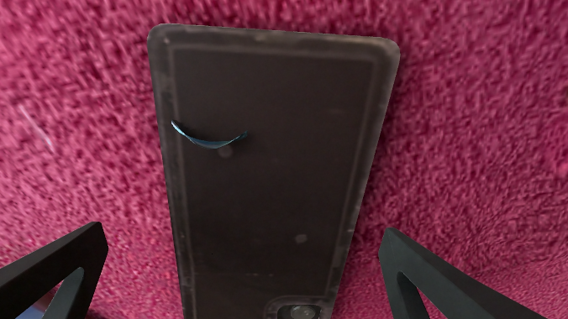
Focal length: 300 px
Prompt: How much distance separates the camera from the dark phone back cover at (x=326, y=106)?
[A] 7.6 in [B] 3.9 in
Response: B

Prompt: distance camera the spot at (x=31, y=101)
[A] 2.5 in [B] 1.0 in [C] 1.6 in [D] 4.1 in
Response: D

Prompt: The spot at (x=164, y=224) is how far from the camera?
[A] 5.4 in [B] 2.8 in
Response: A

Prompt: Seen from the camera, which is farther off, the spot at (x=499, y=235) or the spot at (x=428, y=96)?
[A] the spot at (x=428, y=96) [B] the spot at (x=499, y=235)
Response: B

Prompt: camera to the spot at (x=497, y=113) distance pls
[A] 7.5 in [B] 4.5 in [C] 1.6 in [D] 2.7 in
Response: B

Prompt: Give me the depth of the spot at (x=78, y=111).
[A] 2.2 in [B] 1.1 in [C] 4.2 in [D] 8.2 in
Response: C

Prompt: distance from camera to the spot at (x=127, y=166)?
[A] 2.5 in [B] 1.3 in [C] 0.7 in [D] 4.7 in
Response: D

Prompt: Estimate the distance that separates the dark phone back cover at (x=326, y=106) and the spot at (x=164, y=224).
[A] 2.2 in [B] 5.7 in [C] 9.1 in [D] 3.6 in
Response: D

